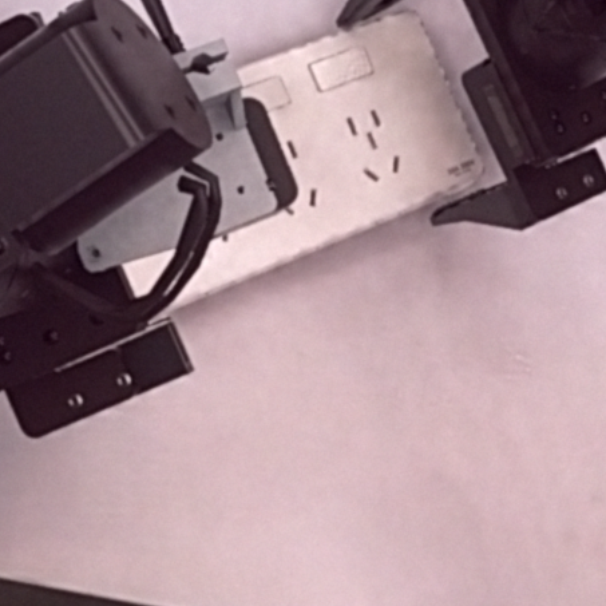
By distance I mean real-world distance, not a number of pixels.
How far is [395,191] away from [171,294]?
0.247 meters

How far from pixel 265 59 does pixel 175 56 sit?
19.2 cm

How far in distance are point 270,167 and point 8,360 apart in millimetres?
115

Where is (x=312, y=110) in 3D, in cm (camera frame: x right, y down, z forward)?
(0.4, -8.7, 73.6)

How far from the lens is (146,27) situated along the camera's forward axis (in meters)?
0.503

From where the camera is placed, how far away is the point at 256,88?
727 mm

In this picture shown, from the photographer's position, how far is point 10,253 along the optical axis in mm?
457

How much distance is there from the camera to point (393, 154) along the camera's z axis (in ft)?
2.447

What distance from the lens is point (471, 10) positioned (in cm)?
66.6

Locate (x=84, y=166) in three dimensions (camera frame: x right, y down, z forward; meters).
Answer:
(-0.059, -0.037, 0.448)

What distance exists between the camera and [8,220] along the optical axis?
455mm

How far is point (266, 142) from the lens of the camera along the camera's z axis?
0.579 metres

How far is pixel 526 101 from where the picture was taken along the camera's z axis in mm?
662

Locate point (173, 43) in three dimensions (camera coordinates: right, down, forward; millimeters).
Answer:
(-46, -92, 580)

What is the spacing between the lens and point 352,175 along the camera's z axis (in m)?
0.737
